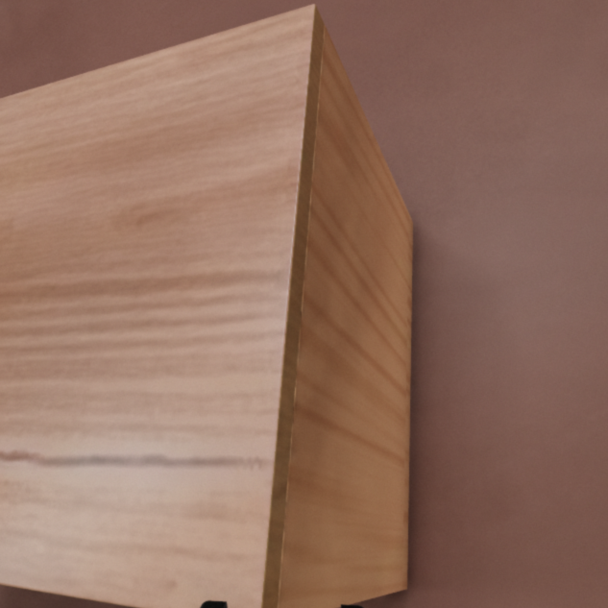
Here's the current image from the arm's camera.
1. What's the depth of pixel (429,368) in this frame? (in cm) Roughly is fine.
40 cm, roughly.
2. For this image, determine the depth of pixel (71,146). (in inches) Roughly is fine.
It's roughly 12 in from the lens.
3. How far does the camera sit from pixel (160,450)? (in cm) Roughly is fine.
Somewhere near 22 cm.
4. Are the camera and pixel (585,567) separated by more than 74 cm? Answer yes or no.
No
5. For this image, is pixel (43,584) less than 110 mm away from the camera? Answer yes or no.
No
